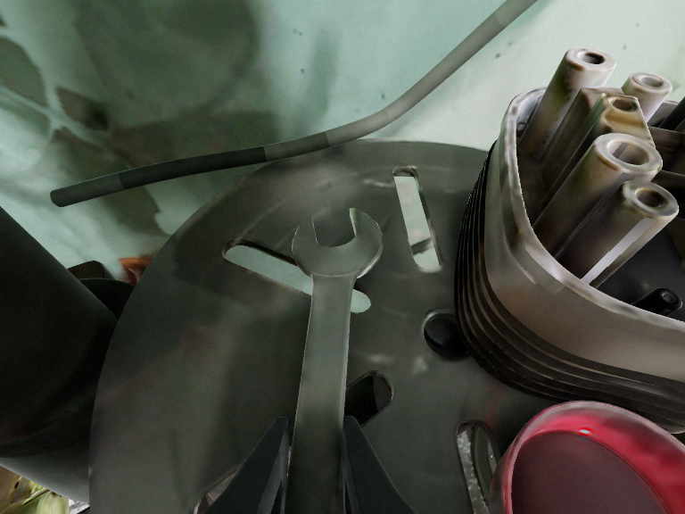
In the real scene, the spot at pixel (247, 215) and the spot at pixel (425, 344) are separated by 110 millimetres, point to point.
In the real scene, the spot at pixel (507, 144) and the cord at (513, 10) are separated by 75 millimetres, point to point.
In the real scene, the grey metal wrench at (334, 272) and the spot at pixel (545, 319) are separated by 69 millimetres, point to point.
In the real scene, the spot at pixel (519, 366) and the spot at pixel (282, 339) are separated by 91 millimetres, point to point.
